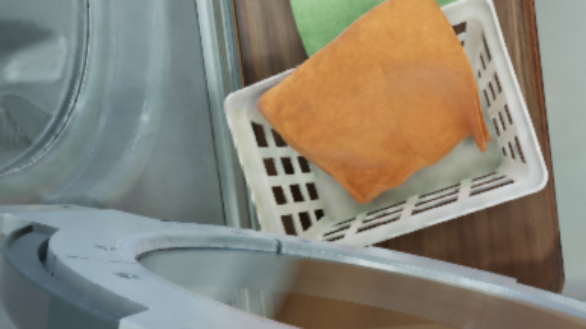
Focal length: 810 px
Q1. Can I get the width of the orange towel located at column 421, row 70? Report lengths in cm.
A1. 10.1 cm.

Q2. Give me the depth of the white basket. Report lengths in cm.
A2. 45.6 cm.

